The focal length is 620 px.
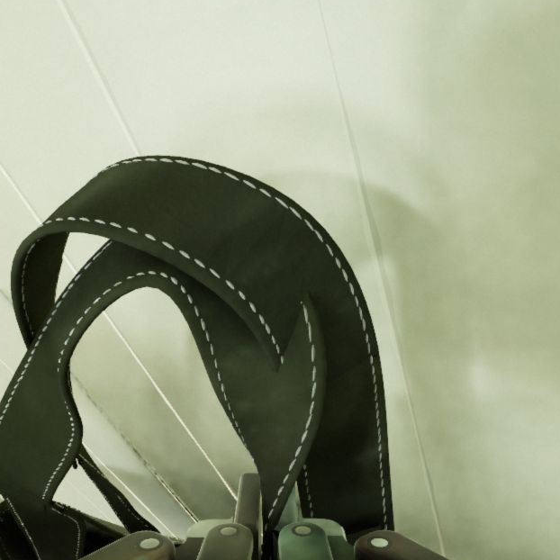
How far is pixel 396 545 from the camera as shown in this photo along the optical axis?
5.79 inches

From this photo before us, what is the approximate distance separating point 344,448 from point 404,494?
20.1cm

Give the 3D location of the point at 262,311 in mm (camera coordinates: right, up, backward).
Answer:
(-4, -7, -138)

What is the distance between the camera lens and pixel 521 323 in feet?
0.729

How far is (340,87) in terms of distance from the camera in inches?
7.01

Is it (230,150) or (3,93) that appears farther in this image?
(3,93)

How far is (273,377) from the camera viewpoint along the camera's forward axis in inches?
5.96

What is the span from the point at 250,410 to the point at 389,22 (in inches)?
4.15

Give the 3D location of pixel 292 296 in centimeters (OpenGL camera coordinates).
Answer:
(0.3, -0.4, -14.2)

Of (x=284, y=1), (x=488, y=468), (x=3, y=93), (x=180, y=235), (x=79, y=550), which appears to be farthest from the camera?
(x=79, y=550)

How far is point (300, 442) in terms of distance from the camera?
0.155 m

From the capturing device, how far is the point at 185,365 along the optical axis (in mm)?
350

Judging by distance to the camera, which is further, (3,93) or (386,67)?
(3,93)

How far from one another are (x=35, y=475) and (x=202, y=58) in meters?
0.154

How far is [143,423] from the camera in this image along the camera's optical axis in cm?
44.7

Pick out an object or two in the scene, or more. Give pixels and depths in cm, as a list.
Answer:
- black bag [279, 272]: 13.9 cm

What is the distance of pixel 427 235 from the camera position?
0.208 m

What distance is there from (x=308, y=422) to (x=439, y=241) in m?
0.086
